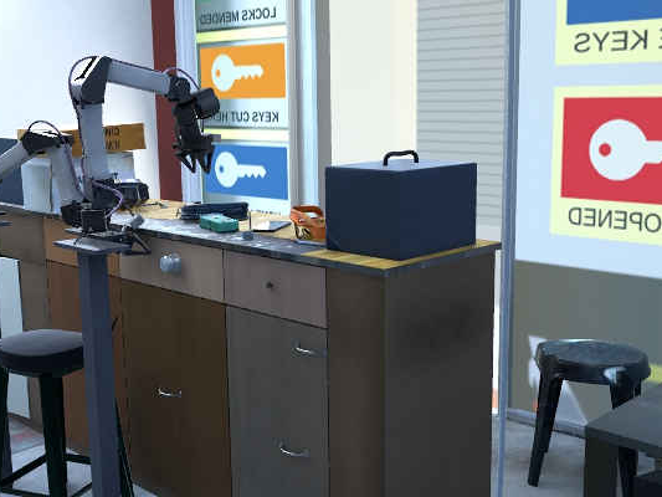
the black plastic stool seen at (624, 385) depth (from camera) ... 2.74m
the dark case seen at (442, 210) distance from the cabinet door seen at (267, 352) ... 0.61m
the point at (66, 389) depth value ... 3.17m
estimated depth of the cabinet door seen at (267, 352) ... 2.34m
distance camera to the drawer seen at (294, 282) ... 2.22m
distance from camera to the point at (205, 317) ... 2.51m
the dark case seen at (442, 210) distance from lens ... 2.16m
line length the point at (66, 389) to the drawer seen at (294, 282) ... 1.36m
